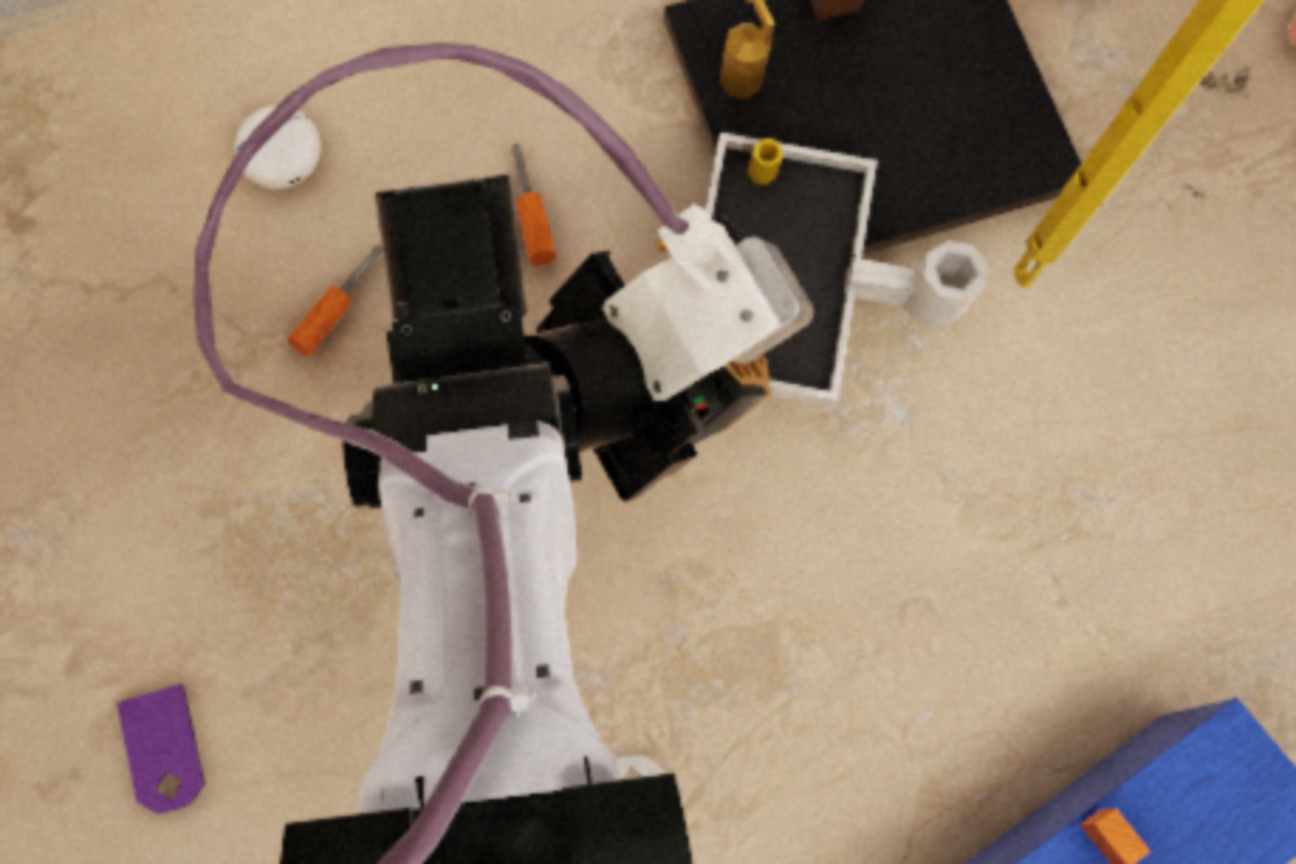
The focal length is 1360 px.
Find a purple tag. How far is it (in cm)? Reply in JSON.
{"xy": [173, 744], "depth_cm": 71.6}
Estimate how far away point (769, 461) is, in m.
0.74
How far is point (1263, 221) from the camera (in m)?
0.76
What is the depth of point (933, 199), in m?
0.76
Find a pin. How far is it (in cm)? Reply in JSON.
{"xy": [328, 314], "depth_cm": 76.4}
